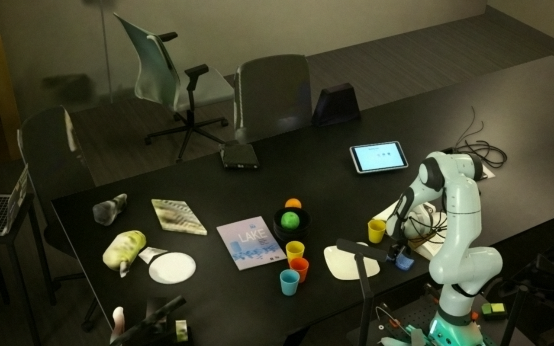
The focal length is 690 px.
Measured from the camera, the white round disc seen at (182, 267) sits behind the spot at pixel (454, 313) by 0.5 m.
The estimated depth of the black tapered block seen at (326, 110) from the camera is 3.7 m.
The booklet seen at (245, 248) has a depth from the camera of 3.0 m.
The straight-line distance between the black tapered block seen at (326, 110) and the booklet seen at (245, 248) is 1.1 m.
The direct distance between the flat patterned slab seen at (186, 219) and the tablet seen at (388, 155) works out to 1.1 m.
